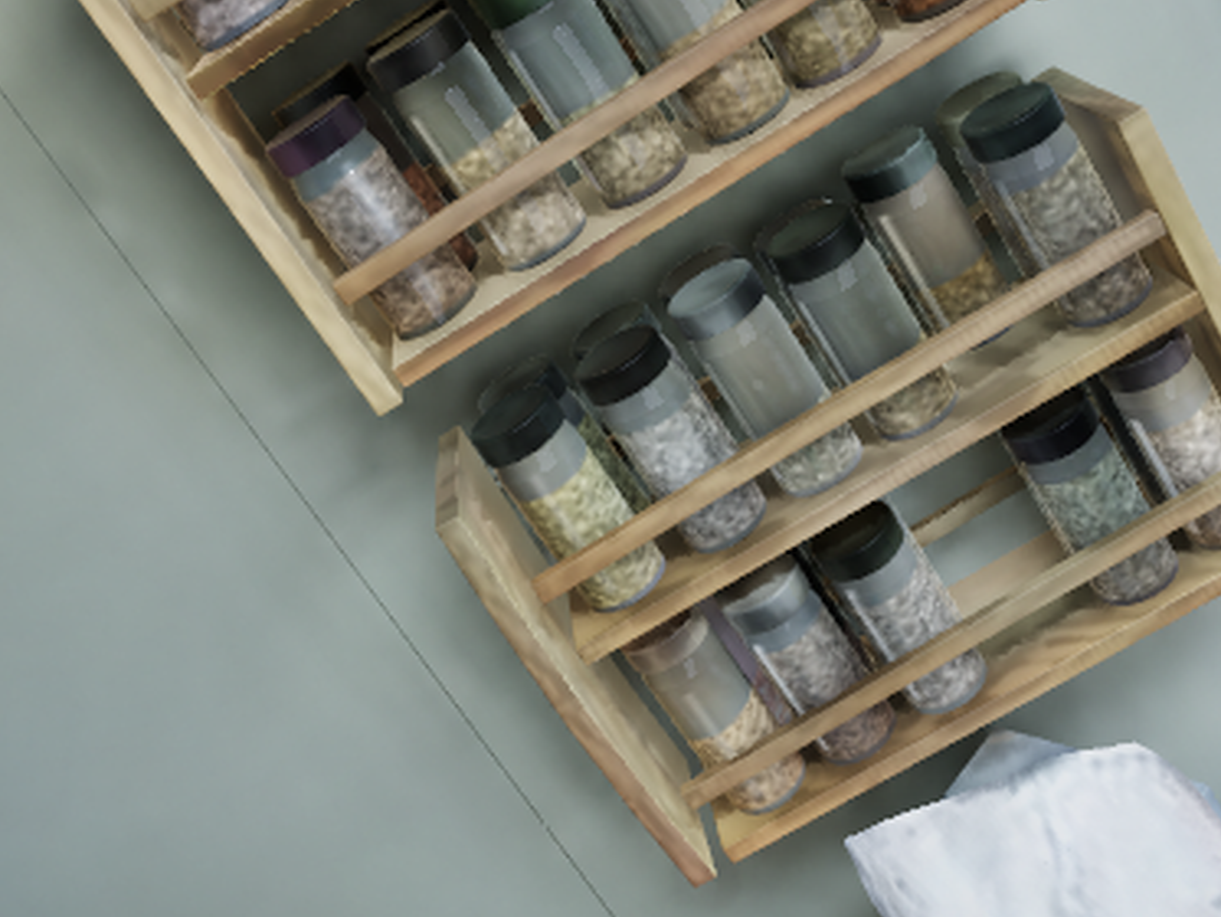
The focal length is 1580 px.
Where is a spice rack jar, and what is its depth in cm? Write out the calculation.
Position in the image: (715, 705)
Edge pixels: (665, 710), (736, 661)
Size in the image = √((736 - 665)² + (710 - 661)²) = 86 px
Real size ≈ 3.9 cm
Depth = focal length · real size / size in the image = 1580 · 3.9 / 86 = 71.7 cm
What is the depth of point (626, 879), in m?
0.838
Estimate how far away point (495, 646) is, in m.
0.789
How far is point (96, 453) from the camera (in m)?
0.737
